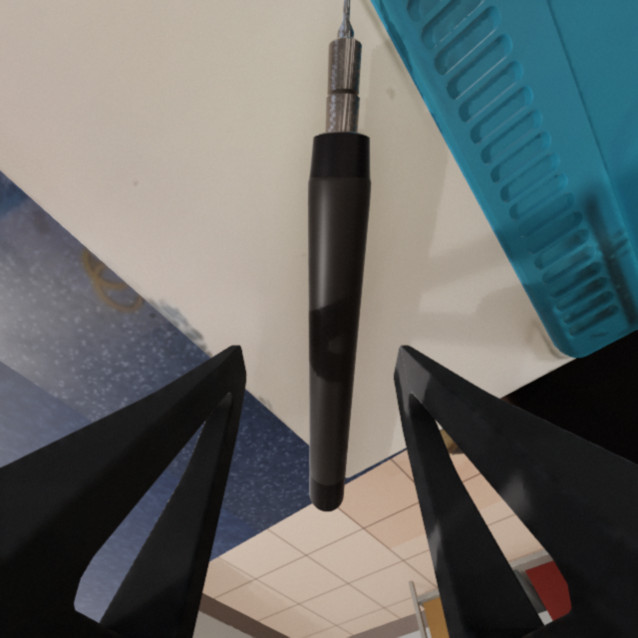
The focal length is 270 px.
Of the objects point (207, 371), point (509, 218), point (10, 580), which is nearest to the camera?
point (10, 580)

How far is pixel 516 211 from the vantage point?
0.282 feet

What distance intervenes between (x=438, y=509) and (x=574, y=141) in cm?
10.4

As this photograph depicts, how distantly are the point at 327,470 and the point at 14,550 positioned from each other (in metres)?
0.103

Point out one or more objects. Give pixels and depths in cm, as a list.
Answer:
- black electric screwdriver (347, 168): 6.8 cm

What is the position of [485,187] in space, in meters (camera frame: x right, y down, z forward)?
(0.050, -0.039, 0.081)

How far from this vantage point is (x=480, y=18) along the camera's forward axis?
2.67 inches

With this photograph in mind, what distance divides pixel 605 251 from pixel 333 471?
0.124m

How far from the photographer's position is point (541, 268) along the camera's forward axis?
0.091 meters

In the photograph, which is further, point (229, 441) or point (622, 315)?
point (622, 315)

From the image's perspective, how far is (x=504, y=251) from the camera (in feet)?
0.307

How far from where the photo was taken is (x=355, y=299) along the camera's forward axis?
8.4 centimetres

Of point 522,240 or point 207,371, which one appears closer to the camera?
point 207,371

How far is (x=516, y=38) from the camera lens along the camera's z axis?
0.067 metres

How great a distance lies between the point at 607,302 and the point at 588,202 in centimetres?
3.8

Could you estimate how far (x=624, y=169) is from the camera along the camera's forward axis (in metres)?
0.080

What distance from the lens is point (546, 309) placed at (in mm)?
97

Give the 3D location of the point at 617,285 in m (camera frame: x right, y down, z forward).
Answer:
(0.102, -0.011, 0.093)
